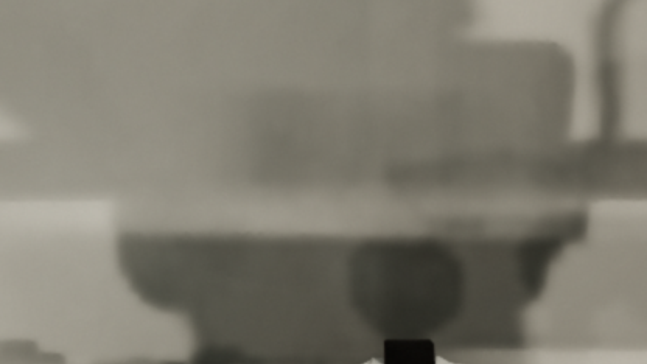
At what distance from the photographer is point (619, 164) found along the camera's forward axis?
19.8 centimetres

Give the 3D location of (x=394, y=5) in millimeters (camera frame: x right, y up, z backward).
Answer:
(12, 31, -182)

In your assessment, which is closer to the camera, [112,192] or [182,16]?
[182,16]

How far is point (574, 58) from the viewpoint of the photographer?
186 millimetres

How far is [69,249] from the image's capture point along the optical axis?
0.216 metres

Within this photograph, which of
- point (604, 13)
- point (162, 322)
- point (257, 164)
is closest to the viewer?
point (604, 13)

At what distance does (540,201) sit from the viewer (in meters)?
0.204

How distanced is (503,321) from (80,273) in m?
0.090

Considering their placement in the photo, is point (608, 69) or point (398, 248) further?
point (398, 248)

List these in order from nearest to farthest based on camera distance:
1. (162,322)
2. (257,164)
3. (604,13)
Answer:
1. (604,13)
2. (257,164)
3. (162,322)

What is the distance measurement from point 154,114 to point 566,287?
0.300 ft

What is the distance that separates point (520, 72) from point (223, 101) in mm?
55

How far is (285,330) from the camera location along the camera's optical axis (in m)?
0.226

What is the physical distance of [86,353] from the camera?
23.2 centimetres

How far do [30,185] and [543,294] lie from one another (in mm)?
107

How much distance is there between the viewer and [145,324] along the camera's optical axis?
0.743 ft

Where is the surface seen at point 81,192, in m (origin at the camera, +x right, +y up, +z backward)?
(-0.047, -0.002, -0.208)

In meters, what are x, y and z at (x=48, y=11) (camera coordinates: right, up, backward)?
(-0.048, 0.030, -0.186)

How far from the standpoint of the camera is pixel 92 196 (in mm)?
208

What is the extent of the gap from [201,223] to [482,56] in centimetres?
6.6

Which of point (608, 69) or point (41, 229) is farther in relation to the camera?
point (41, 229)

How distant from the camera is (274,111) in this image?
0.195 metres
